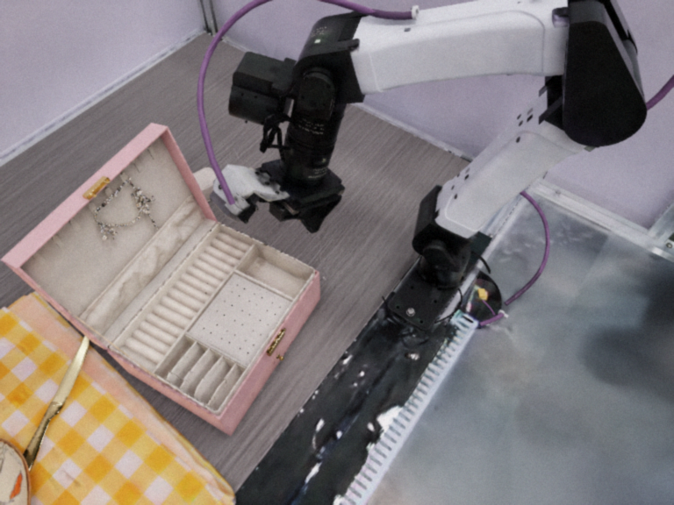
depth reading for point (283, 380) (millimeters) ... 678
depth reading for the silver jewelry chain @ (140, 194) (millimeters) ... 605
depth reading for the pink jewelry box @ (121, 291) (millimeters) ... 626
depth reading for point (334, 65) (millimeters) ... 459
